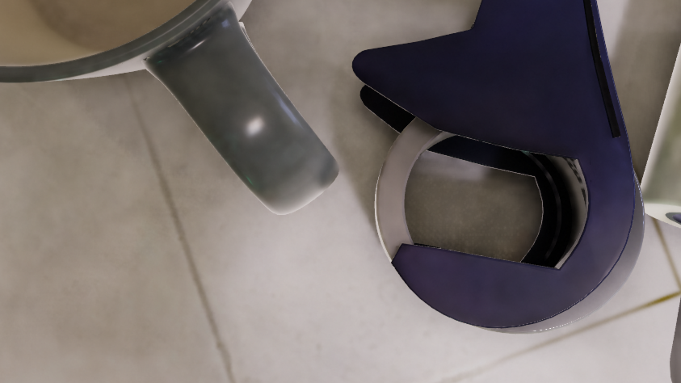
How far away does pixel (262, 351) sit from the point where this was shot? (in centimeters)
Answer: 28.6 centimeters
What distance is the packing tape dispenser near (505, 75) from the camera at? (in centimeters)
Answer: 23.2 centimeters
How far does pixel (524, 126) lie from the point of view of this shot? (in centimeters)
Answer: 23.2 centimeters
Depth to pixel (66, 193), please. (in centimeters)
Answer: 29.1 centimeters
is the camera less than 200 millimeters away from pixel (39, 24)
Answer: No
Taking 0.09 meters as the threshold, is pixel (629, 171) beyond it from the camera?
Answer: Yes
